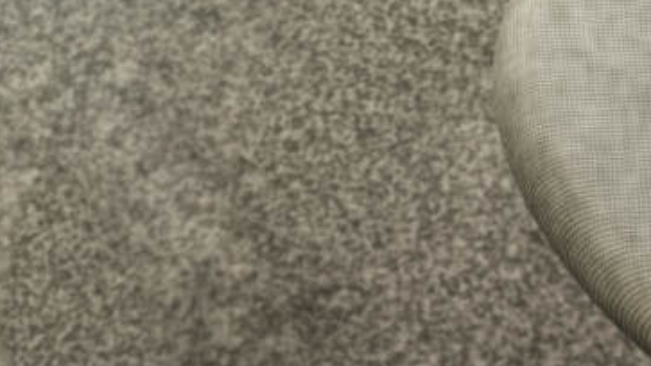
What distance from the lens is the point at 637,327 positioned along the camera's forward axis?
1.258 metres

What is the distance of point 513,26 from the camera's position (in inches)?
52.13

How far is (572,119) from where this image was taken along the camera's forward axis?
128.9 centimetres

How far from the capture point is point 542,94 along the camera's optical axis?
51.07 inches

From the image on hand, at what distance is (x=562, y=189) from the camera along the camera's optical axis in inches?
50.29

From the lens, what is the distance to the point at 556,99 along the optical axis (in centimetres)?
129.5

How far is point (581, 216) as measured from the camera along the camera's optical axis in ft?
4.167

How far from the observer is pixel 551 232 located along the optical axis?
1285 millimetres

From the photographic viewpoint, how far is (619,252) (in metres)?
1.259

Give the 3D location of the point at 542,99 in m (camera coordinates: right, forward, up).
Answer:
(0.111, 1.296, 0.043)

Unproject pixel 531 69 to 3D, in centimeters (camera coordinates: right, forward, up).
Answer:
(10.6, 130.5, 5.9)

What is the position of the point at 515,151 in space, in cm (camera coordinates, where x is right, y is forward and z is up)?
(9.7, 130.0, 1.6)
